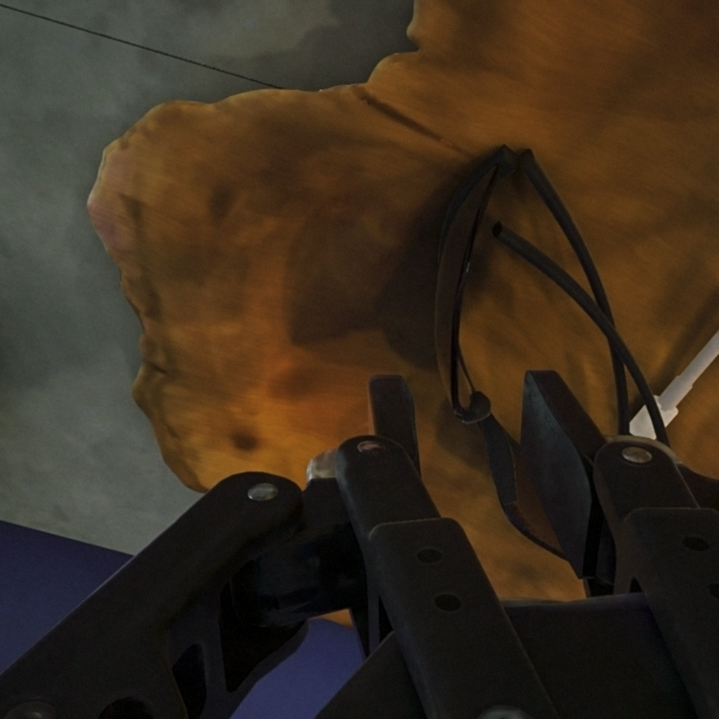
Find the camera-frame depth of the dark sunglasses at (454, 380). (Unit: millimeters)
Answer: 200mm.
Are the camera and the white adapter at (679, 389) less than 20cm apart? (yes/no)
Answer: No.
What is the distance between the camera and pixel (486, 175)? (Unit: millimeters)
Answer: 193mm.
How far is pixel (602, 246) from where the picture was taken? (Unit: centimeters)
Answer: 23.0cm.
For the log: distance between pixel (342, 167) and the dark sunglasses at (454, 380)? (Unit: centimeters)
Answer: 5.9cm.
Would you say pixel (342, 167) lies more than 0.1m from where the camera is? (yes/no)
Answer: Yes.
